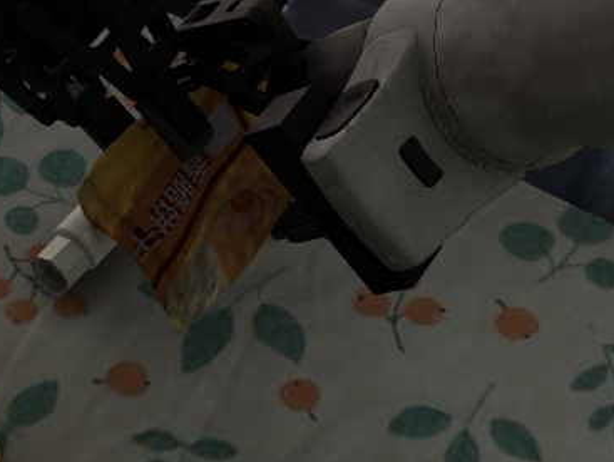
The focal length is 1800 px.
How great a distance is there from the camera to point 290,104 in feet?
2.365

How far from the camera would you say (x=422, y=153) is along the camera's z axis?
709 millimetres

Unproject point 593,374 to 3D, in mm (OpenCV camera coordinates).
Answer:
(161, 81, 1028)

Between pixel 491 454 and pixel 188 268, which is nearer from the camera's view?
pixel 188 268

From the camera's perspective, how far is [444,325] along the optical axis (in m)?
1.047

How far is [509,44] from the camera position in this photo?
671 millimetres

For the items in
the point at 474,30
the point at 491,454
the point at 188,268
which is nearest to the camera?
the point at 474,30

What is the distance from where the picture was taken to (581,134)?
67.6cm

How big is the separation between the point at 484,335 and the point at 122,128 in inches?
10.97

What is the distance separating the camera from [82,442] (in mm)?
997

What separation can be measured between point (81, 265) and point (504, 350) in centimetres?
24.9

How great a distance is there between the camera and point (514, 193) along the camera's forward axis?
110.9cm

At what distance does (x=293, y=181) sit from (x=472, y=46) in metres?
0.095

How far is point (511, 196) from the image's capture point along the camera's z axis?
43.60 inches

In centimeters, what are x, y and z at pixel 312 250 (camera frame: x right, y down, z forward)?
(0.3, 1.1, 108.1)

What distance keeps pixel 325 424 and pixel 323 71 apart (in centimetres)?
29.3
